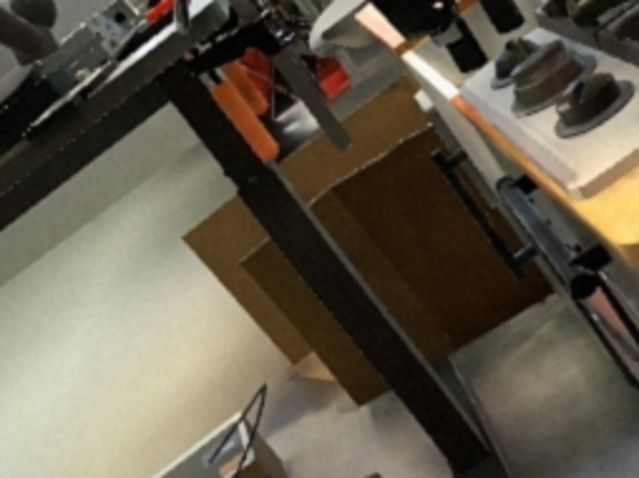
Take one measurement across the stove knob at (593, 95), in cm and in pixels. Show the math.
Actual span ≈ 3.5 cm
Opposite edges: (558, 113), (618, 83)
Apparent span = √((618 − 558)² + (113 − 83)²) = 67 px
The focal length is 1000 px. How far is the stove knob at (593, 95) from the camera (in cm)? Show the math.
Distance from the camera = focal length × actual span ÷ apparent span = 1000 × 3.5 ÷ 67 = 52.2 cm
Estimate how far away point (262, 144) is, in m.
1.07
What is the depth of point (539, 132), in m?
0.58
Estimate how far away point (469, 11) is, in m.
1.10
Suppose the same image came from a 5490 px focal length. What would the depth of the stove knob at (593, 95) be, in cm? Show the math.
Distance from the camera = focal length × actual span ÷ apparent span = 5490 × 3.5 ÷ 67 = 286.8 cm
